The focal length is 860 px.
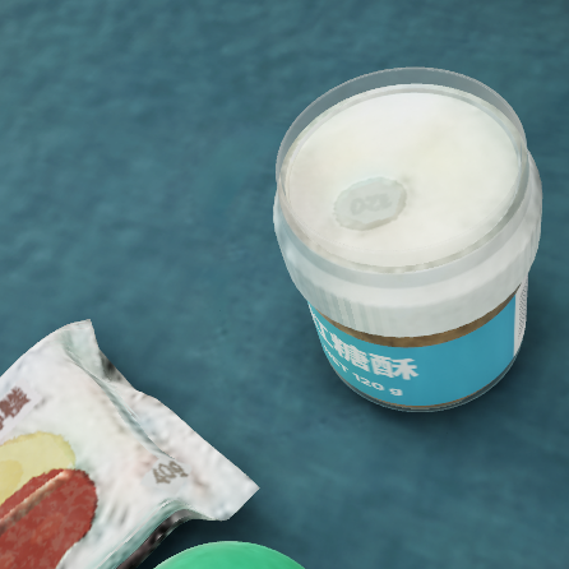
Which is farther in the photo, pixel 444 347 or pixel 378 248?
pixel 444 347

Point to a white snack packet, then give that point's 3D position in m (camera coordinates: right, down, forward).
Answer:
[74, 465], at (-0.064, 0.055, 0.262)

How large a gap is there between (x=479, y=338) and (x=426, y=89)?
0.072m

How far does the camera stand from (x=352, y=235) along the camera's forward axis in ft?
0.728

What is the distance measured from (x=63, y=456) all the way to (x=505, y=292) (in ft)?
0.464

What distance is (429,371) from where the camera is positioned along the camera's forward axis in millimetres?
250

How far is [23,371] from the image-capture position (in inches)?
10.92

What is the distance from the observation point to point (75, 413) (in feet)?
0.888

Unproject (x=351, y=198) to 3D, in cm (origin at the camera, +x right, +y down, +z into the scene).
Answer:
(1.8, -2.3, 22.9)

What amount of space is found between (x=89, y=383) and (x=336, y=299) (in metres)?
0.098

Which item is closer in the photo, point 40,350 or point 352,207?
point 352,207

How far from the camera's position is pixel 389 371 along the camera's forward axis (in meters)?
0.253

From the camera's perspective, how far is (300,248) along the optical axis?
0.742 ft

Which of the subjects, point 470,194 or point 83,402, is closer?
point 470,194

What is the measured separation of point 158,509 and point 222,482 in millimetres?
20

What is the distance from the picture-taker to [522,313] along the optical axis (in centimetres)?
26.0

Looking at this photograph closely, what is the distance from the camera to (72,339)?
0.296m

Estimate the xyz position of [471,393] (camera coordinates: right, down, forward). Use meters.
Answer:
(0.058, 0.034, 0.267)
